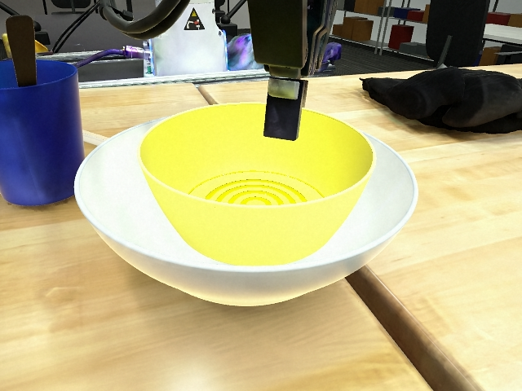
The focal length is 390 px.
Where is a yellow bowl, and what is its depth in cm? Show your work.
Location: (238, 213)
Edges: (148, 184), (366, 184)
Size in the image = 366 - 148 = 218 px
True size ≈ 9.3 cm
Depth = focal length × true size / size in the image = 390 × 9.3 / 218 = 16.6 cm
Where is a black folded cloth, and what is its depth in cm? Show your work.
Location: (443, 107)
Edges: (437, 127), (445, 66)
Size in the image = √((445 - 437)² + (127 - 66)²) = 62 px
True size ≈ 7.6 cm
Depth = focal length × true size / size in the image = 390 × 7.6 / 62 = 47.8 cm
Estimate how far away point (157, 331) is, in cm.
20.6
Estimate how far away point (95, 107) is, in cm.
50.5
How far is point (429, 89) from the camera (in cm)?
45.5
